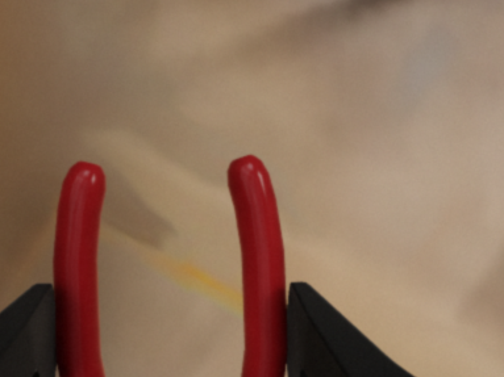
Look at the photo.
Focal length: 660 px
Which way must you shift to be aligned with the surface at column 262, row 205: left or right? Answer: Right, I think.
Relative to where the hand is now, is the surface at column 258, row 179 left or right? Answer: Hmm, right.
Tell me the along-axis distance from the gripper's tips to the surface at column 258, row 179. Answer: Estimated 1 centimeter.
